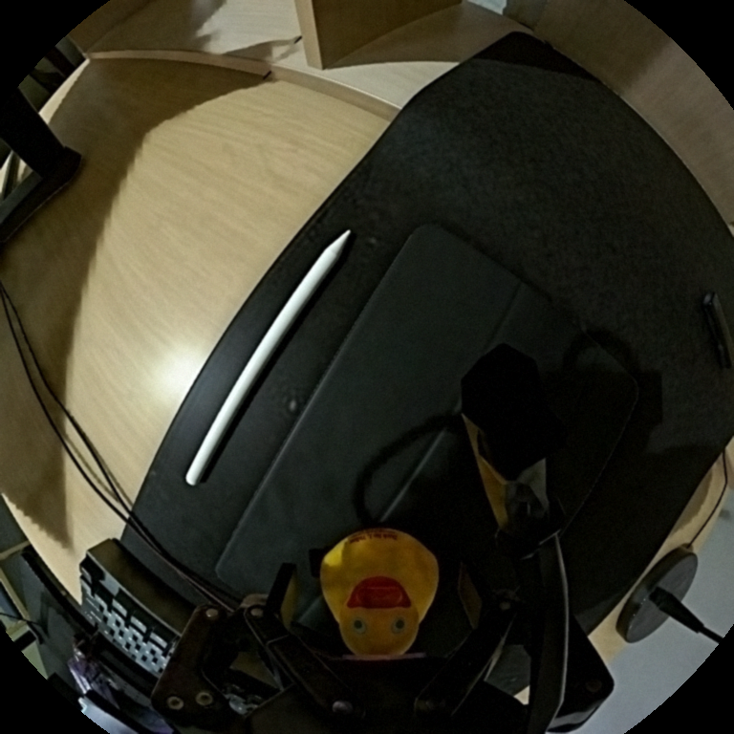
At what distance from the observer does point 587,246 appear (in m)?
0.146

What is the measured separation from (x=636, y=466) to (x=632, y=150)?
0.844 ft

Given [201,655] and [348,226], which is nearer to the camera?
[201,655]

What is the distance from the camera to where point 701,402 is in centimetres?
14.4

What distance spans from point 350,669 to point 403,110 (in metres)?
0.275

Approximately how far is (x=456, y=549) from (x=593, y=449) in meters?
0.102

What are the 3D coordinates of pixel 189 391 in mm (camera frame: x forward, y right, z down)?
(165, -107, 15)

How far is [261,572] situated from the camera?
0.151 m

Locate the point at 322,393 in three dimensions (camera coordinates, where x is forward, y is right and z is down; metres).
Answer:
(0.149, -0.022, 0.013)

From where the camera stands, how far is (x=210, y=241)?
17.0cm

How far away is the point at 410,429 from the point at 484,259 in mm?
96

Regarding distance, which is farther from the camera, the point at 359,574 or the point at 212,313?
the point at 212,313

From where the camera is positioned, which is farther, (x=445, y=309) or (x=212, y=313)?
(x=212, y=313)

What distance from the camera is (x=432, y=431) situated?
5.86 inches

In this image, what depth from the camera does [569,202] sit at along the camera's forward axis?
143 mm

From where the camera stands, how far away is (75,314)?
0.560 feet

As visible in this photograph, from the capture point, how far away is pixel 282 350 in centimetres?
16.5
